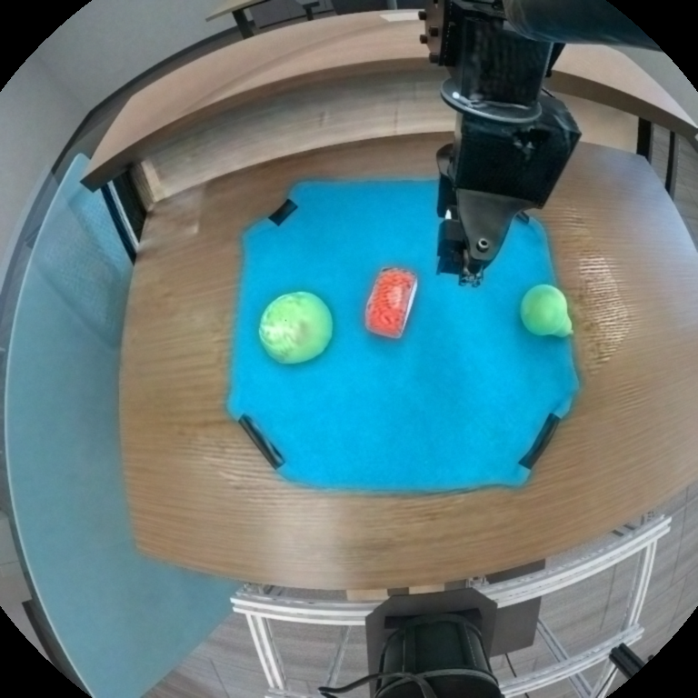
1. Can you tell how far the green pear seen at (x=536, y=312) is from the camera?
19.3 centimeters
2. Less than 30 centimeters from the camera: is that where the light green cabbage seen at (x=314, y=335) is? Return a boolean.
true
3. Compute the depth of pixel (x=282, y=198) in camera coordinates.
29.4 centimeters
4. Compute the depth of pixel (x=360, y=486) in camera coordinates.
21.9 centimeters
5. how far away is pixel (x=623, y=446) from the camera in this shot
18.6 centimeters
